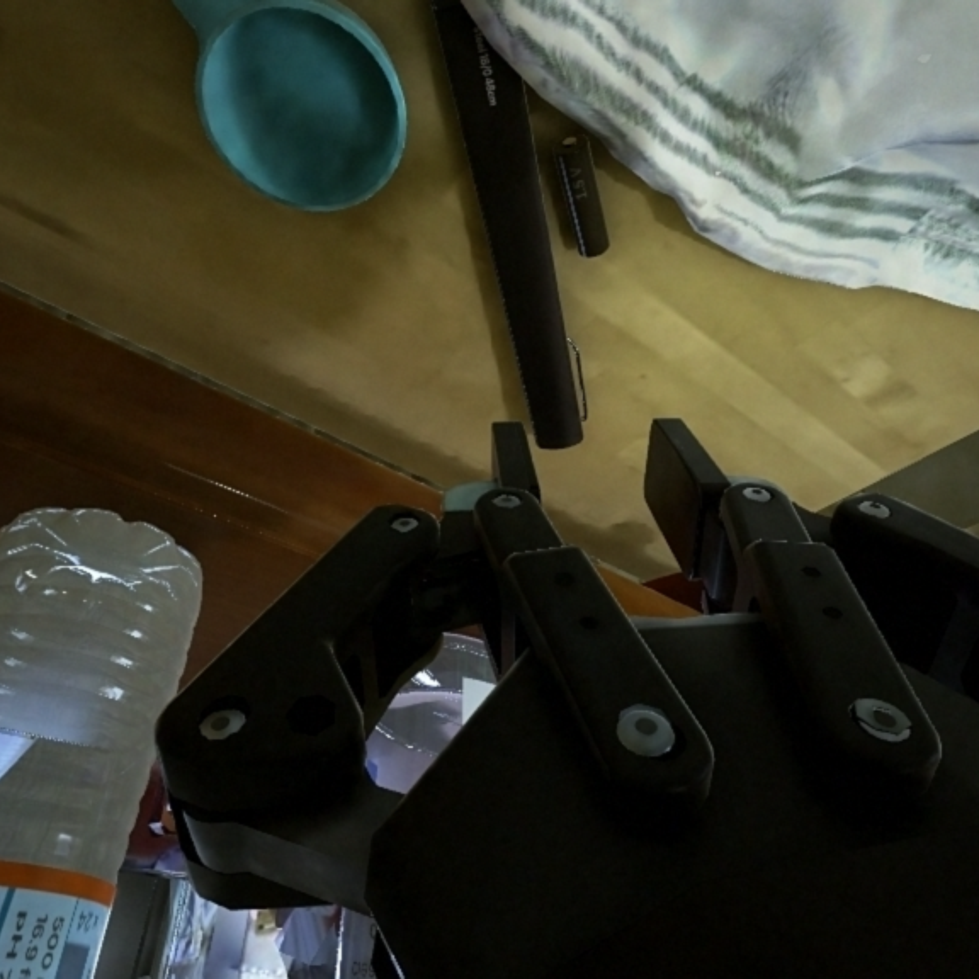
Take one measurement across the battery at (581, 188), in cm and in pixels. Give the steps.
Actual span ~ 5.1 cm
Opposite edges: (568, 136), (598, 256)
Apparent span = sqrt((598 - 568)**2 + (256 - 136)**2) = 124 px
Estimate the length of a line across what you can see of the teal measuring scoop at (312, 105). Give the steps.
Actual span ~ 7.1 cm
Opposite edges: (197, 105), (404, 105)
Apparent span = 404 - 197 = 207 px
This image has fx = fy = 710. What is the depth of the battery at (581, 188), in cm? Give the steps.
Depth = focal length * actual span / apparent span = 710 * 5.1 / 124 = 29.2 cm
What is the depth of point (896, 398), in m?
0.398
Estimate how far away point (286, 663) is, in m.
0.088
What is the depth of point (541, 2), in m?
0.223
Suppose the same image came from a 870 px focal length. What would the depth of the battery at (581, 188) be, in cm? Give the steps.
Depth = focal length * actual span / apparent span = 870 * 5.1 / 124 = 35.8 cm
